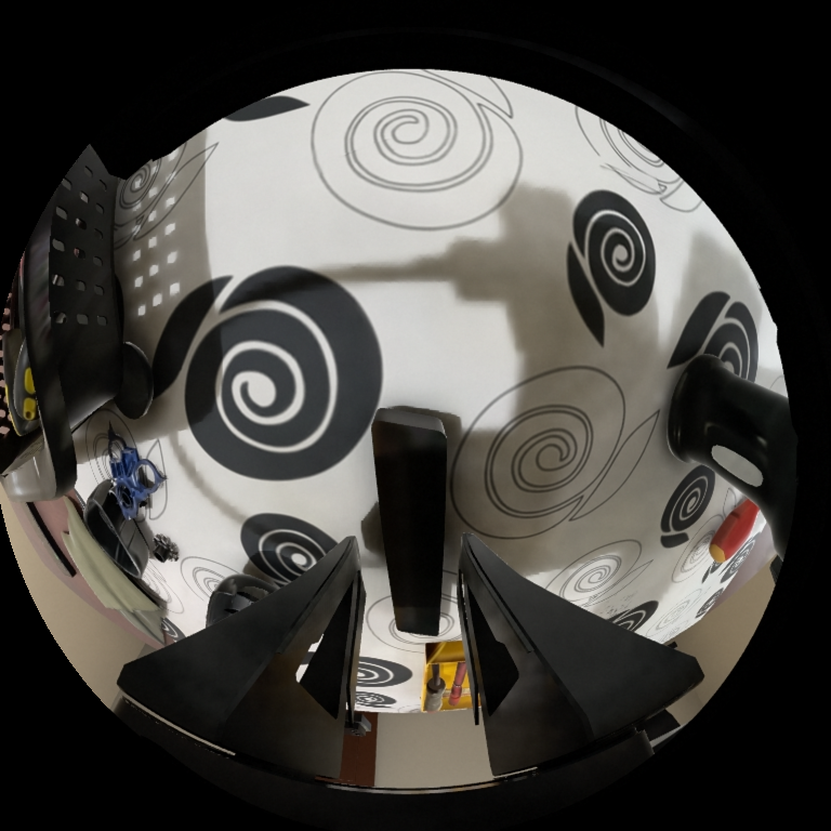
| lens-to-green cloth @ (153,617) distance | 0.14 meters |
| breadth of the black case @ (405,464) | 0.02 meters |
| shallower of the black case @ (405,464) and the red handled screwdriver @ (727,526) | The black case |
